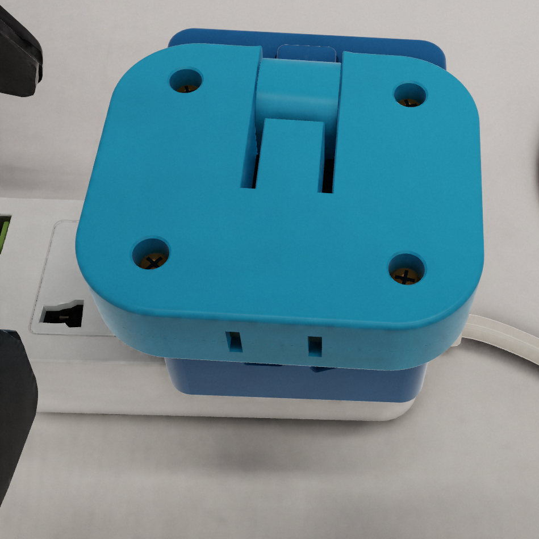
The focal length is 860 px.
Would the gripper still be short of the point at column 427, row 91 after advancing 0.02 metres in the direction it points? Reply YES or NO. Answer: YES
Estimate how far the light blue flat plug at column 328, row 240 sits to the left or right of the gripper tips. Answer: 0.002 metres left
For alignment with the point at column 427, row 91, what lateral step should the arm take? Answer: 0.015 metres right
